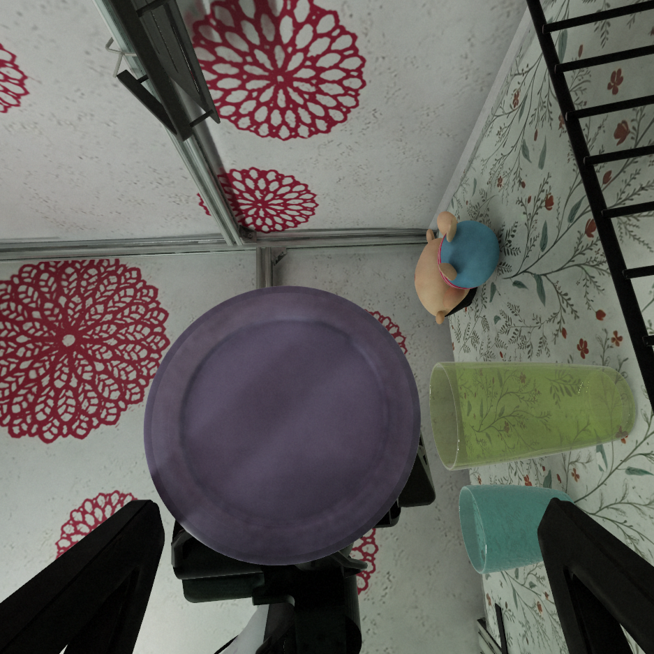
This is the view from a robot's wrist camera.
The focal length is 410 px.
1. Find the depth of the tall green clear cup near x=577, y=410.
approx. 10.9 inches
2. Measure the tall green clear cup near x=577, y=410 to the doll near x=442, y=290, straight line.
approx. 12.2 inches
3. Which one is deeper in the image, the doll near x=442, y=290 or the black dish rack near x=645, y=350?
the doll
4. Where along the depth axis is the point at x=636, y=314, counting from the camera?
approx. 5.1 inches
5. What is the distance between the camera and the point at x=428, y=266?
approx. 22.6 inches
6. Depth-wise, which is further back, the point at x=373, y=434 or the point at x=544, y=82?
the point at x=544, y=82
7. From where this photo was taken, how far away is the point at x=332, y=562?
approx. 11.7 inches
